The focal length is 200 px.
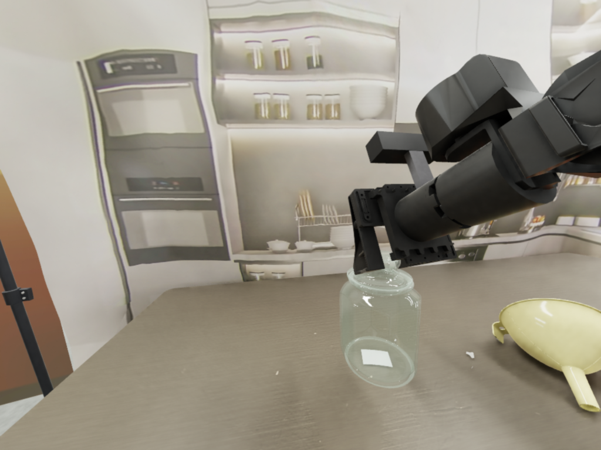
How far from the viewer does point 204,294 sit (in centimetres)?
58.3

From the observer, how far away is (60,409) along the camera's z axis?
0.869ft

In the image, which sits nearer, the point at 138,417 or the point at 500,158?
the point at 500,158

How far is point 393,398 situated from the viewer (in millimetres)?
266

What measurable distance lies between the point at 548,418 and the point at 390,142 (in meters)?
0.375

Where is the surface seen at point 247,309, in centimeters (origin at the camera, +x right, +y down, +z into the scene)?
(-13.2, 20.9, 49.7)

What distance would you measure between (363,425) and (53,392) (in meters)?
0.434

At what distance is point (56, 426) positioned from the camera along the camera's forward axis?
245 mm

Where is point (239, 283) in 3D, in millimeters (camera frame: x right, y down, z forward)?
(-199, 191, 649)

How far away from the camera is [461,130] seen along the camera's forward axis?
6.34 inches

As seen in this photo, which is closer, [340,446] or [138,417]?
[340,446]

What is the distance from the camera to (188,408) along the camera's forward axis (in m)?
0.261

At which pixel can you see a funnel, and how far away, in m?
(540, 322), 0.291 m

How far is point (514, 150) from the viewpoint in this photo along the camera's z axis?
118 millimetres

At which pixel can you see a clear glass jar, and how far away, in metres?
(387,364), 0.265 metres

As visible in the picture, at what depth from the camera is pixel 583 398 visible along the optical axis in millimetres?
243

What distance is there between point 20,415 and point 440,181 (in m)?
1.948

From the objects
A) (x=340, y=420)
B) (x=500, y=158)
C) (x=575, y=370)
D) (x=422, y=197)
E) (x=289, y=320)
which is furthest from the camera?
(x=289, y=320)

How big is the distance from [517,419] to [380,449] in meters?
0.173
